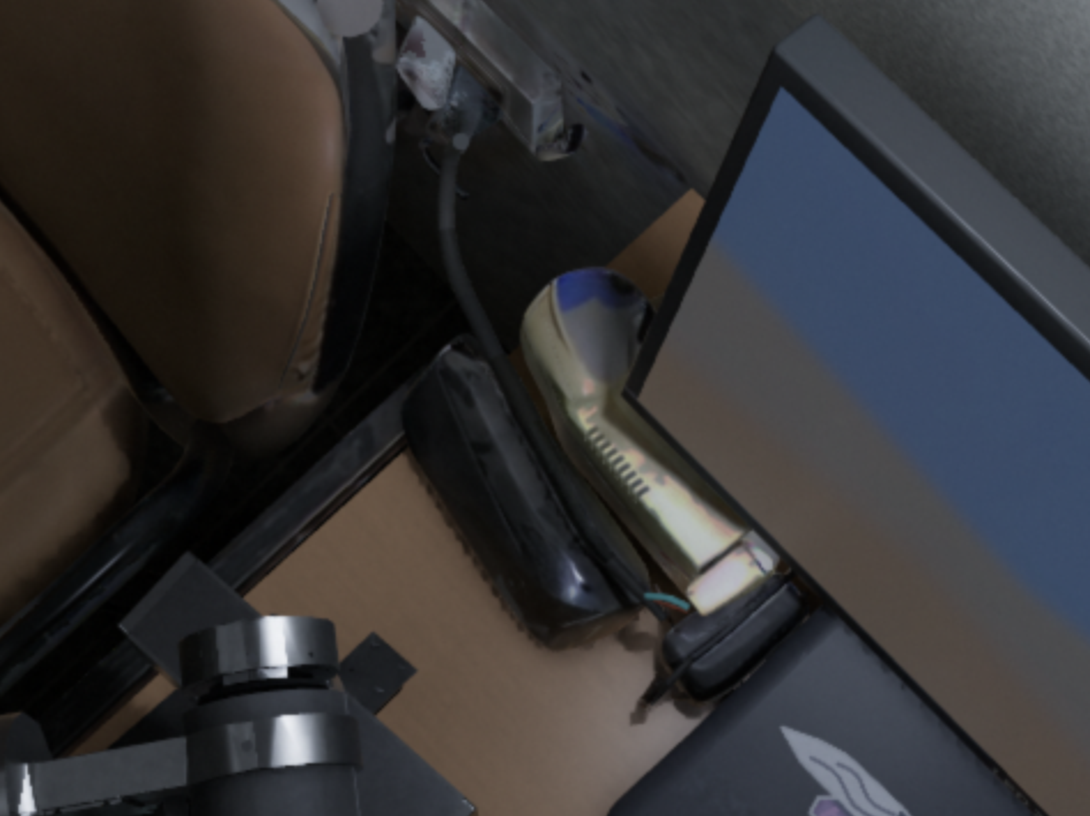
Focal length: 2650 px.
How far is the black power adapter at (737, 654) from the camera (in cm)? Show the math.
Real span ≈ 7.5 cm
Edges: (690, 696), (804, 597)
Apparent span = √((804 - 690)² + (696 - 597)²) = 151 px
Distance from the camera = focal length × real span / apparent span = 2650 × 7.5 / 151 = 131.6 cm
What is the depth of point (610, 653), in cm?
133.2
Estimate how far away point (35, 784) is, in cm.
94.3
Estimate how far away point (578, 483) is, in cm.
132.5
